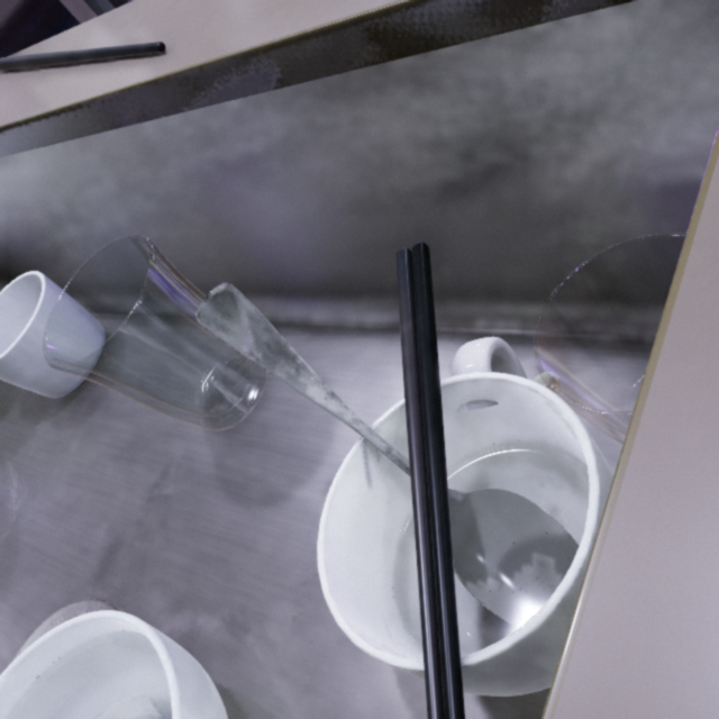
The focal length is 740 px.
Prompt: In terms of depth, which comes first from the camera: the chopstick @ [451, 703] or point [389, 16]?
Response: the chopstick @ [451, 703]

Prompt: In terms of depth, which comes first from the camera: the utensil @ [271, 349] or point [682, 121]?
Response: point [682, 121]

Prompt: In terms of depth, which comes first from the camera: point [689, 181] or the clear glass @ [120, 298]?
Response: point [689, 181]

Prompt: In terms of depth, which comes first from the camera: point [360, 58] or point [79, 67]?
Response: point [360, 58]

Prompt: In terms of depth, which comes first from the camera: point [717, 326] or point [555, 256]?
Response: point [717, 326]

